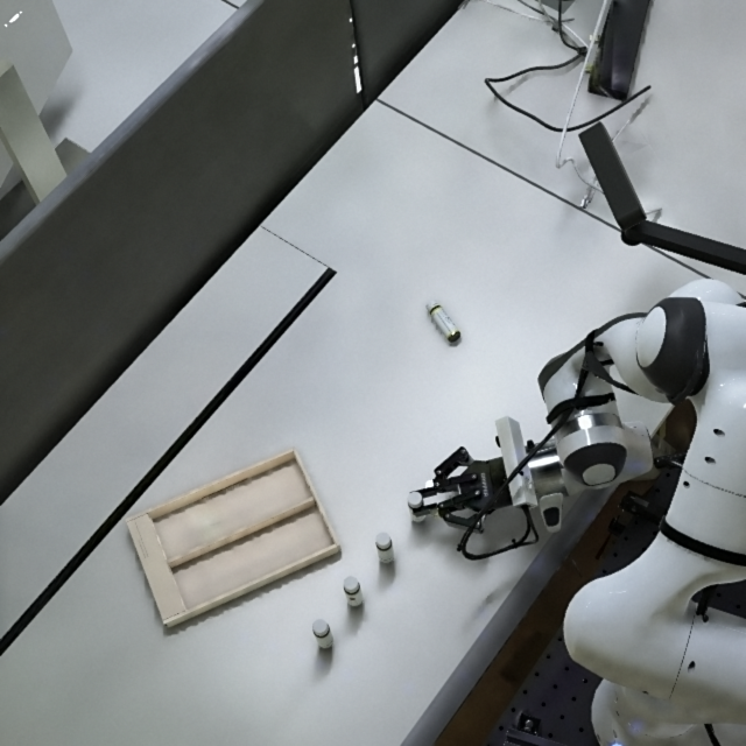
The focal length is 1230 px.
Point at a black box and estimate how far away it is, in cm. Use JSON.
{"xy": [617, 76], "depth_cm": 223.5}
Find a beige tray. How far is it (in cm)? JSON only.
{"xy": [243, 544], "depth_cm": 189.1}
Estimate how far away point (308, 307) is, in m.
2.086
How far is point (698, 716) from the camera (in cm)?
132.8
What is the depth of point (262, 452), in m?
1.964
